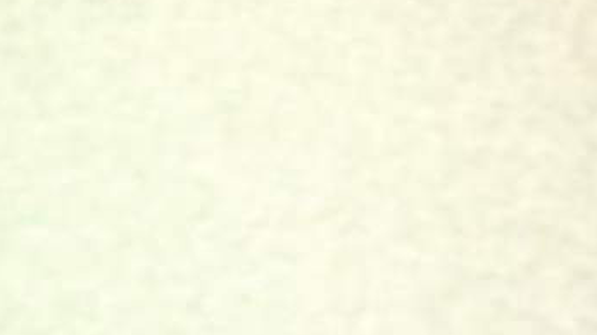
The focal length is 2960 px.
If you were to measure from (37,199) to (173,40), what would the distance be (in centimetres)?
4.2

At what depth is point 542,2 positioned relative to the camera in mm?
550

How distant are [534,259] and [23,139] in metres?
0.092

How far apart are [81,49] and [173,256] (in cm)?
4.9

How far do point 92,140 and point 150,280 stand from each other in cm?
3.2

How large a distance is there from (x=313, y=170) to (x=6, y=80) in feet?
0.192

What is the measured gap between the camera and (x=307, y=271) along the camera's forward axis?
501mm

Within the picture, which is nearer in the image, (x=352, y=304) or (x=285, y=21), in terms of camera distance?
(x=352, y=304)

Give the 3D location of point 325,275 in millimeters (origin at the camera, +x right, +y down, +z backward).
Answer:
(5, 18, -501)

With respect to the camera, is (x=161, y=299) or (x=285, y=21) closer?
(x=161, y=299)

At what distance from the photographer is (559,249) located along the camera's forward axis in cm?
50.9

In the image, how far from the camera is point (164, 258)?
50.3 centimetres

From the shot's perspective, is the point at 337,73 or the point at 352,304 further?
the point at 337,73

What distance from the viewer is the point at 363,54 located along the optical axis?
21.04 inches

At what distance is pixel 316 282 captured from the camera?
500mm

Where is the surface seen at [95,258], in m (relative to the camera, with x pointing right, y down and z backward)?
(-0.035, 0.015, -0.504)

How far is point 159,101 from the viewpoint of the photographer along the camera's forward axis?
52.4 cm

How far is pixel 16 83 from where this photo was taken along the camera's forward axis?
0.527 m

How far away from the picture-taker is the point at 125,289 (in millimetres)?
500

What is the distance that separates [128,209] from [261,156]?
0.084ft

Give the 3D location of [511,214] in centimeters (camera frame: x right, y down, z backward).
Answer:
(3.7, 0.8, -51.3)
